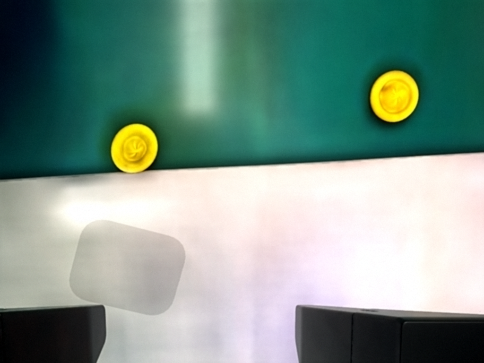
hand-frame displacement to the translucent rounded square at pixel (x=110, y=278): left: 0.043 metres; down: 0.010 metres; forward: 0.066 metres
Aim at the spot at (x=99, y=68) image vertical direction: up
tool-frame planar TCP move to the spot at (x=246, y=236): right: 0.014 metres; up: 0.006 metres
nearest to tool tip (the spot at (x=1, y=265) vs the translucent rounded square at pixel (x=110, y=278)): the translucent rounded square at pixel (x=110, y=278)
